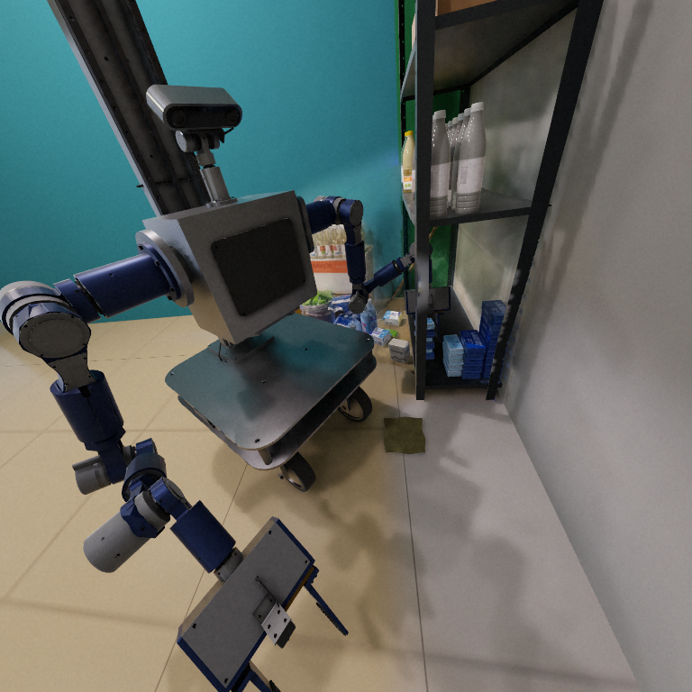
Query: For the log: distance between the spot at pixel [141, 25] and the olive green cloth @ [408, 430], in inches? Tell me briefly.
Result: 48.6 inches
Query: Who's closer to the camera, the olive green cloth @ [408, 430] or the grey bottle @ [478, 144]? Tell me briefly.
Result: The grey bottle is closest.
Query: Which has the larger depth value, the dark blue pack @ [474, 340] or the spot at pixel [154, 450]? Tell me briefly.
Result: The dark blue pack @ [474, 340], I'd say.
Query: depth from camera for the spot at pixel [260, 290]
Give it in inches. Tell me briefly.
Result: I'd estimate 24.3 inches.
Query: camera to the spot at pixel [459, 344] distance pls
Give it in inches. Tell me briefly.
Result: Estimated at 39.2 inches.
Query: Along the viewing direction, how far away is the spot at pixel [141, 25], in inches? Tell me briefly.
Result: The depth is 21.2 inches.
